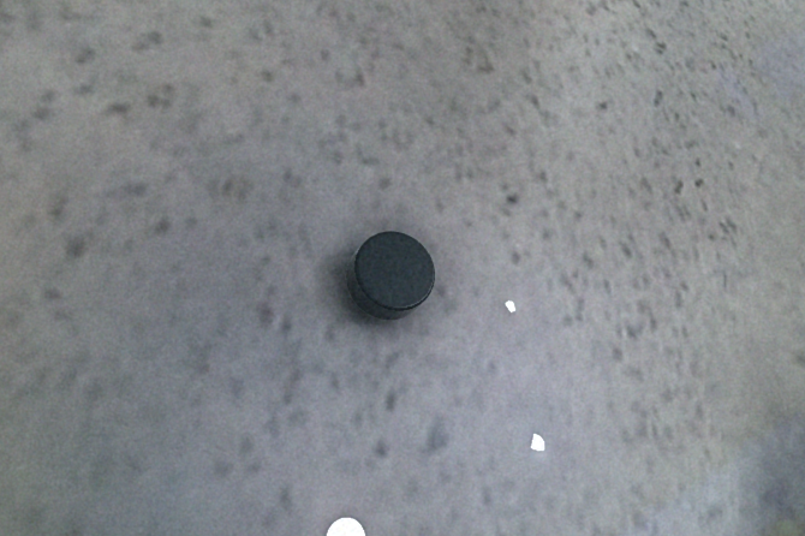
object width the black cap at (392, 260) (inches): 0.6
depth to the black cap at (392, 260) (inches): 3.2
